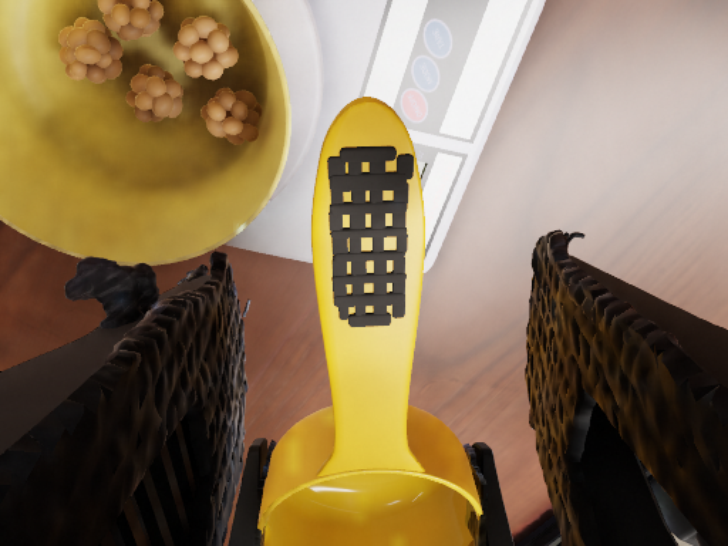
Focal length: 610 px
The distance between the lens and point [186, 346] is 0.064 metres.
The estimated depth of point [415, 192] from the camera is 0.112 metres.
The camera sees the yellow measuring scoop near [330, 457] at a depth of 0.152 metres.
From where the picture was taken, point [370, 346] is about 0.131 metres away.
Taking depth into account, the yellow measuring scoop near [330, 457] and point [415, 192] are 0.075 metres apart.
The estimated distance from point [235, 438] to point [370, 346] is 0.052 metres.
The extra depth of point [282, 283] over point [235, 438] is 0.254 metres.
